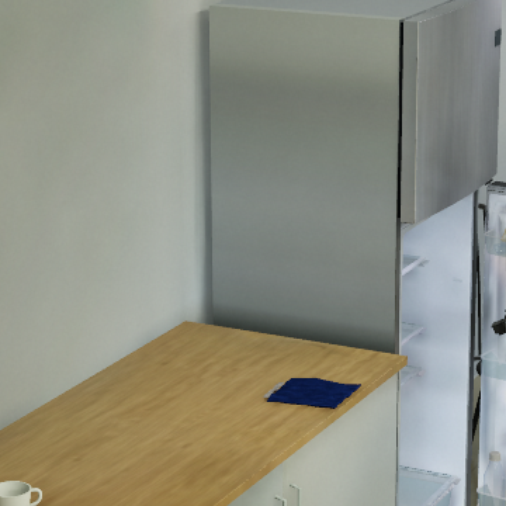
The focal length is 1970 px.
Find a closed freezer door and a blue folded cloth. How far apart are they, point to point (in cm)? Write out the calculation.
Closed freezer door: pixel (456, 56), depth: about 477.0 cm
Blue folded cloth: pixel (300, 392), depth: about 448.2 cm
Difference across the image: about 88.3 cm
Depth difference = 477.0 - 448.2 = 28.8 cm
Straight-line distance = sqrt(difference across the image^2 + depth difference^2) = sqrt(88.3^2 + 28.8^2) = 92.9 cm
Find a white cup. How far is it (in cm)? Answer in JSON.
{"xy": [17, 494], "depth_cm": 388.9}
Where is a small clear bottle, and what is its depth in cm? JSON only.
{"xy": [499, 478], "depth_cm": 525.0}
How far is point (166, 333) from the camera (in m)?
4.91
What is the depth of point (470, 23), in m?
4.82
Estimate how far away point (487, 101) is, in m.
5.02
